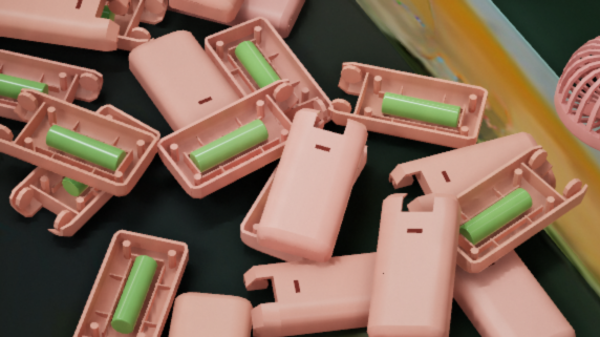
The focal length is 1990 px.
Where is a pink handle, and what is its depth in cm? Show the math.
Position in the image: (154, 264)
Endpoints: (91, 290), (167, 317)
Size in the image = sqrt((167 - 91)**2 + (317 - 290)**2) = 81 px
True size ~ 4.8 cm
Distance = focal length * true size / size in the image = 1990 * 4.8 / 81 = 117.9 cm
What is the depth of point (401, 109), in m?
1.257
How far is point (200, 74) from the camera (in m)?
1.266
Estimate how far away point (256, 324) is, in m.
1.149
